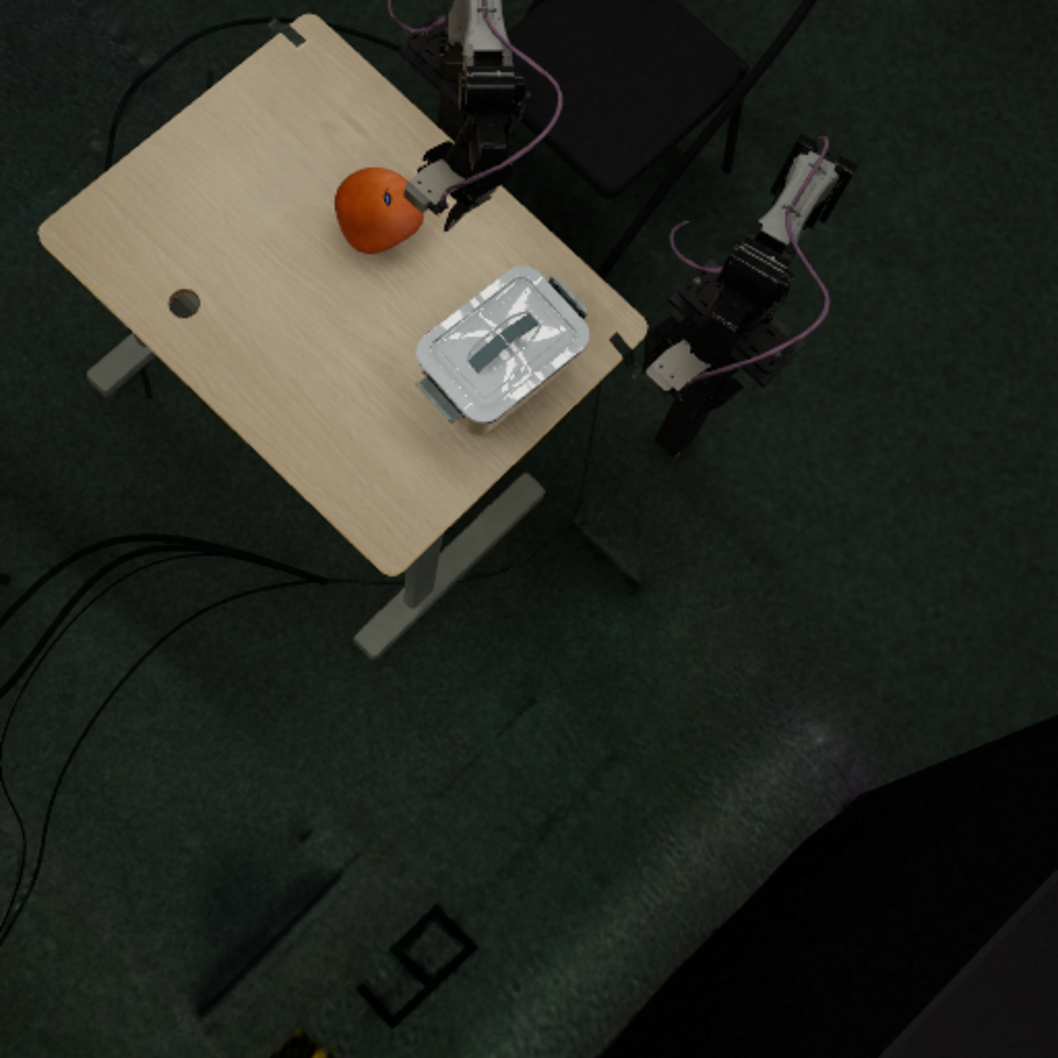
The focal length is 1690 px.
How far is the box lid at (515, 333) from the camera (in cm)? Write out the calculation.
Real size ≈ 23.8 cm
Endpoints: (444, 391), (561, 296)
Apparent size = sqrt((561 - 444)^2 + (391 - 296)^2) = 151 px
Distance = focal length * real size / apparent size = 1690 * 23.8 / 151 = 266.4 cm
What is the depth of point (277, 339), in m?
2.661
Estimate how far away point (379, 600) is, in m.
3.163
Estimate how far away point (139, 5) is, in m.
3.458
